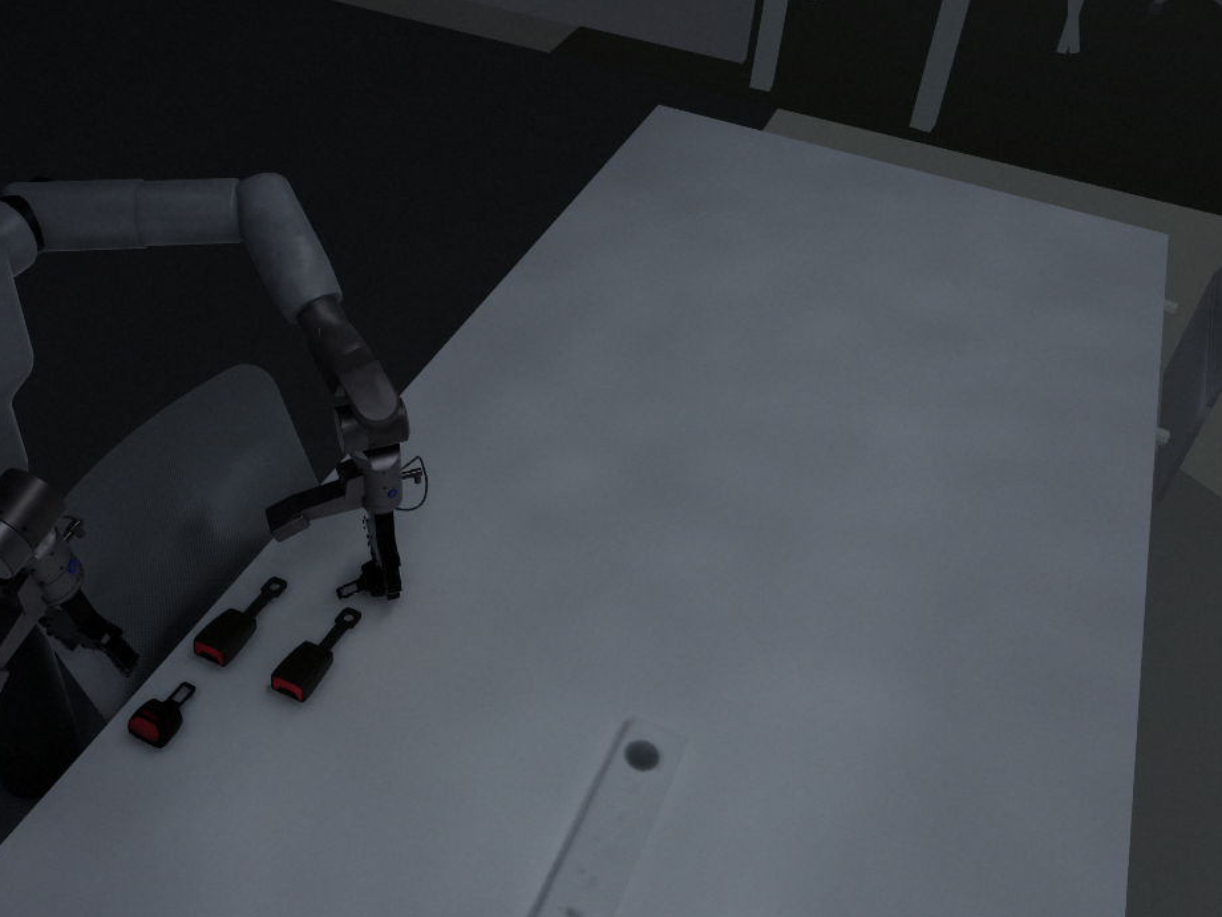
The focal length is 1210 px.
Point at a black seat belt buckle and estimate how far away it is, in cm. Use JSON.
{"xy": [222, 638], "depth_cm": 155.0}
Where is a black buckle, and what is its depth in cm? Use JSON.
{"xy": [156, 722], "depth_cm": 145.0}
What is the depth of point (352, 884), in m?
1.339
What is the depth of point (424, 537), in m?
1.753
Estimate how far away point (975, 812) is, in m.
1.452
